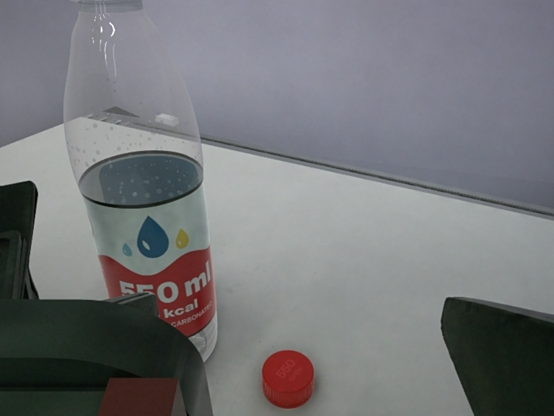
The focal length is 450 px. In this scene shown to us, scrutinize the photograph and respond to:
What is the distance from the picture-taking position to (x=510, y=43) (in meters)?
0.454

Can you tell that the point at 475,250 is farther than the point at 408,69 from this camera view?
No

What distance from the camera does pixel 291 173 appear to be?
1.692ft

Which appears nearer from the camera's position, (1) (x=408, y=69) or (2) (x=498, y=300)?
(2) (x=498, y=300)

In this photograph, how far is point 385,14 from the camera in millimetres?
498

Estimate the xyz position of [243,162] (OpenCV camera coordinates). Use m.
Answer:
(-0.040, -0.054, 0.542)

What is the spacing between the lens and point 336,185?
19.26 inches

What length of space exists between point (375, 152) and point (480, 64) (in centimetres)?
15.8

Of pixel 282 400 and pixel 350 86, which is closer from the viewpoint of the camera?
pixel 282 400

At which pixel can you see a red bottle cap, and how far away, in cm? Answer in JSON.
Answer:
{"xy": [286, 385], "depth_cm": 25.7}

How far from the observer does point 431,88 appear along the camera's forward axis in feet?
1.674

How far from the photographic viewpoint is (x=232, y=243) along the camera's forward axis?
1.313 ft

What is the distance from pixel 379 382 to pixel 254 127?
1.475 feet

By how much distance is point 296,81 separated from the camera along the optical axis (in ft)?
1.930

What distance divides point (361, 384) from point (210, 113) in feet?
1.647

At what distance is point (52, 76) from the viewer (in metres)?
0.664

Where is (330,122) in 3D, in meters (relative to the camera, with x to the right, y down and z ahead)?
(0.070, -0.112, 0.591)

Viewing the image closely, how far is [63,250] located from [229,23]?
368mm
